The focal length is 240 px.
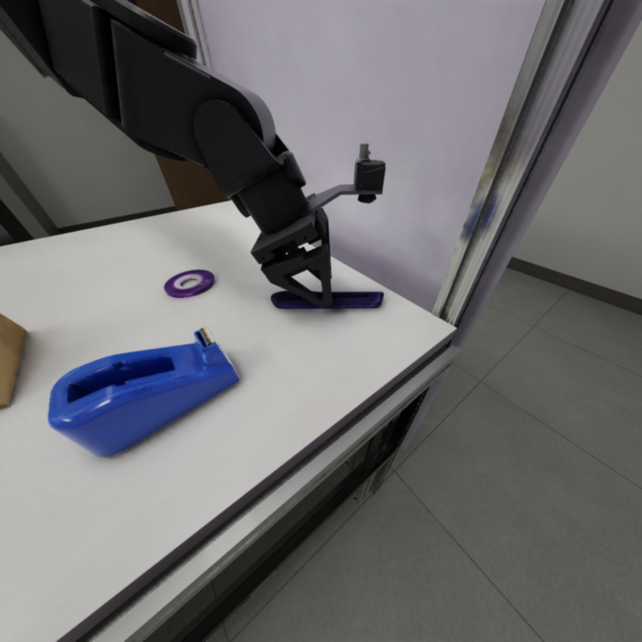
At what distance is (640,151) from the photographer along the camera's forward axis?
47.01 inches

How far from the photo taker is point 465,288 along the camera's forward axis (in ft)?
0.819

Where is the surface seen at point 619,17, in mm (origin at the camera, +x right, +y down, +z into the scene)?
(177, -180, 142)

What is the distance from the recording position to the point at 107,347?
0.267 m

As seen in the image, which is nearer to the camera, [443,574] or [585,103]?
[585,103]

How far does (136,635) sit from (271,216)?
0.968 feet

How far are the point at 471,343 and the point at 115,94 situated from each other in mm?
1481

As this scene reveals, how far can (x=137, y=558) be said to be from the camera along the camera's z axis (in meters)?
0.139

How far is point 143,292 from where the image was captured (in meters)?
0.348

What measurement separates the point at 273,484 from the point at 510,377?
1.308 metres

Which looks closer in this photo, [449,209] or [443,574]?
[449,209]

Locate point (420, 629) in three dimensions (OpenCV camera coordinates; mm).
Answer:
(243, 752, 582)

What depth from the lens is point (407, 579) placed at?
0.643m

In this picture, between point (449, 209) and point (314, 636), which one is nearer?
point (449, 209)

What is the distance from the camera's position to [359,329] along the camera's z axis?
27.9 centimetres

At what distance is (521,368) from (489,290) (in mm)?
1205

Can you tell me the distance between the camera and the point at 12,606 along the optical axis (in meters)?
0.127

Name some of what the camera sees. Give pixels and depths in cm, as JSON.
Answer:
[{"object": "blue tape dispenser", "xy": [134, 395], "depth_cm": 16.8}, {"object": "purple tape roll", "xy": [172, 284], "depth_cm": 35.0}]
